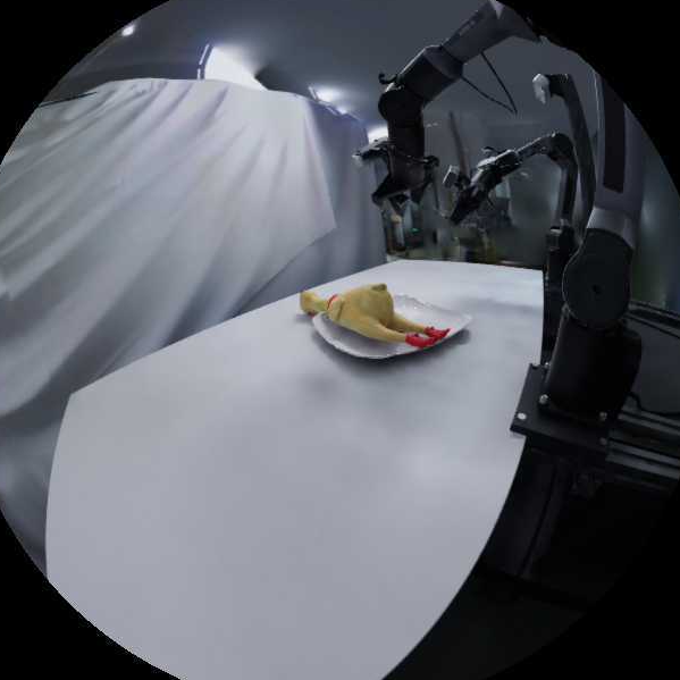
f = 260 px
depth of the yellow rubber chicken at pixel (357, 310)
I need it in m. Answer in JSON. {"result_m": 0.396}
Quick one: depth of the spot at (522, 285)? I need it in m. Answer in JSON. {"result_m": 0.628}
Quick sanity check: the spot at (572, 327) more than 0.08m out from the camera? Answer in JSON. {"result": true}
Depth estimate for the spot at (311, 302), please. I need it in m. Answer in JSON. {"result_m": 0.546}
